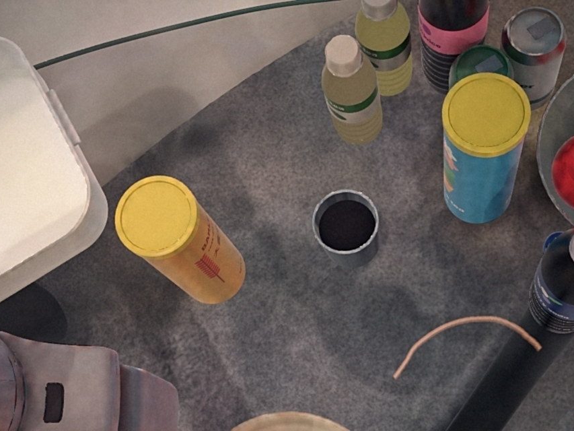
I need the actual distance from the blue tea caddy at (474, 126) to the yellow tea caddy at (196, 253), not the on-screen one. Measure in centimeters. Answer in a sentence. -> I get 24.9 centimetres.
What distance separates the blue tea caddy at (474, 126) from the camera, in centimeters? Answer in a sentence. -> I'd estimate 71.2 centimetres.
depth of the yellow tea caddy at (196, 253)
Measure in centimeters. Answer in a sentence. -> I'd say 76.2 centimetres.
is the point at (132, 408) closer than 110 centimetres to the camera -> yes
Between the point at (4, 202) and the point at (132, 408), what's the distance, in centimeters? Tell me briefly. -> 51.3 centimetres or so.
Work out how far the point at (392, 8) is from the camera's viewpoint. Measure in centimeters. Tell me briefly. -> Depth: 80.2 centimetres.
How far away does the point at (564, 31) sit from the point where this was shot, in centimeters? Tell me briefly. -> Looks like 81.5 centimetres.
